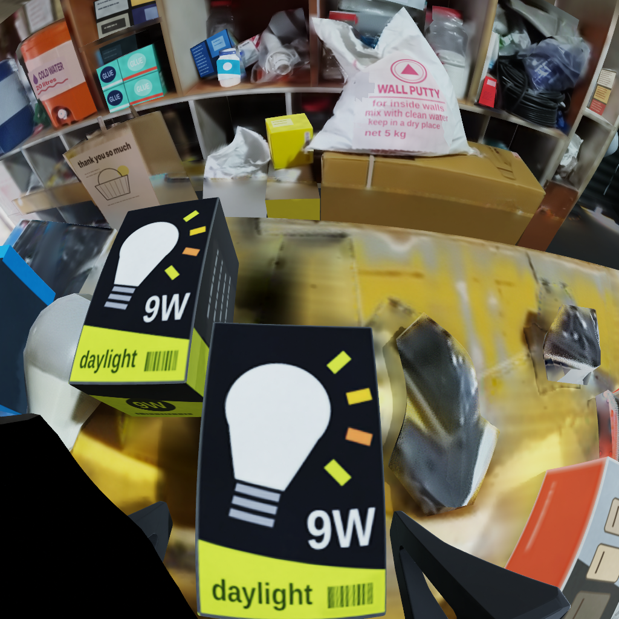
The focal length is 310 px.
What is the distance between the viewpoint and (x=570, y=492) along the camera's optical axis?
0.09m

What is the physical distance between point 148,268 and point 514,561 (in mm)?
235

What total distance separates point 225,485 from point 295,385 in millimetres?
40

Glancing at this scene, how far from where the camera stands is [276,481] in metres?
0.08

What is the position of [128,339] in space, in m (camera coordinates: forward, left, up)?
(0.111, 0.074, -0.012)

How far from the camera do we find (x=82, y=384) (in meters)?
0.10

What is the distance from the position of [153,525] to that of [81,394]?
0.08 m

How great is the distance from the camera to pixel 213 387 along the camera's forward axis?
0.10m

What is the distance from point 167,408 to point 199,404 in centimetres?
2.1

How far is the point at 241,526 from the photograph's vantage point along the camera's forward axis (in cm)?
7.7

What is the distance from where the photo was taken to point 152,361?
10.6 centimetres

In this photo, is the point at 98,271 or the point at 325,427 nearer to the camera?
the point at 325,427

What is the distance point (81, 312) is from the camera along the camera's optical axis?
0.13m

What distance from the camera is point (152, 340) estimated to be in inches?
4.34

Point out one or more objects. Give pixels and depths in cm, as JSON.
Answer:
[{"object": "black green bulb box", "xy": [273, 510], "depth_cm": 8.0}]

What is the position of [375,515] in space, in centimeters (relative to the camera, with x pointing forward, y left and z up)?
(7.8, -2.0, -6.2)

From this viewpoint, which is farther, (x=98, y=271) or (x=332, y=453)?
(x=98, y=271)

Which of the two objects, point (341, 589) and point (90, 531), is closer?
point (90, 531)
